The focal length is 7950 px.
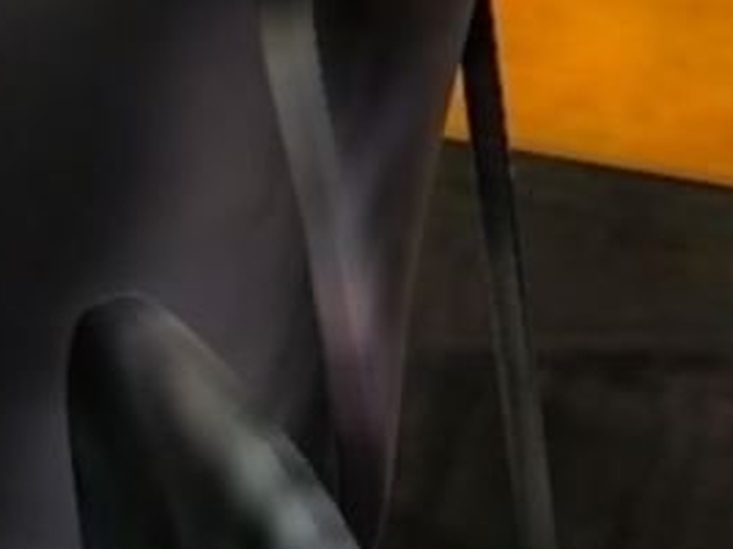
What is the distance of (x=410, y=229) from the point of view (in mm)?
2235

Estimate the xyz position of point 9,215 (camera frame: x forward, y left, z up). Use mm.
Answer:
(2503, 112, 19)

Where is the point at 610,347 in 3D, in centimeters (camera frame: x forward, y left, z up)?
(307.1, -9.4, -2.8)

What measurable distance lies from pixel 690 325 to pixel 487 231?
29.0 cm

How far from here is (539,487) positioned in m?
2.903

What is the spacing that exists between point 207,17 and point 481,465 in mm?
509

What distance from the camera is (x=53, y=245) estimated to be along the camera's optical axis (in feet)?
8.182

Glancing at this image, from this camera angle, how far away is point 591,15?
320.7 cm

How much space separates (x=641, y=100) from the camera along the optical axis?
10.406ft

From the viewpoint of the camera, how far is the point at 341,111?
2142 mm

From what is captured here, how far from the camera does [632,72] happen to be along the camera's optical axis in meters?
3.183

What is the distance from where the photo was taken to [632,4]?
3213 millimetres

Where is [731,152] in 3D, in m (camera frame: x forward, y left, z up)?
(3.152, -0.145, 0.048)

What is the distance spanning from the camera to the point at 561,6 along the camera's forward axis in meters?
3.210
